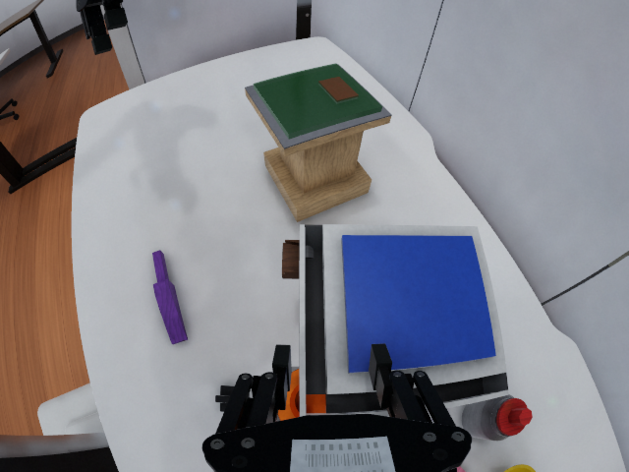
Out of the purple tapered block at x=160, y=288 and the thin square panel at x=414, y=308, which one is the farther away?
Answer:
The purple tapered block
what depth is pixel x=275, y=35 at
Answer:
66.0 cm
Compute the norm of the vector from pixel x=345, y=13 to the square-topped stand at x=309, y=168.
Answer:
44.2 cm
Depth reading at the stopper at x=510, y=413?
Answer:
22.2 cm
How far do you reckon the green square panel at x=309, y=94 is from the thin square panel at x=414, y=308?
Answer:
22.8 cm
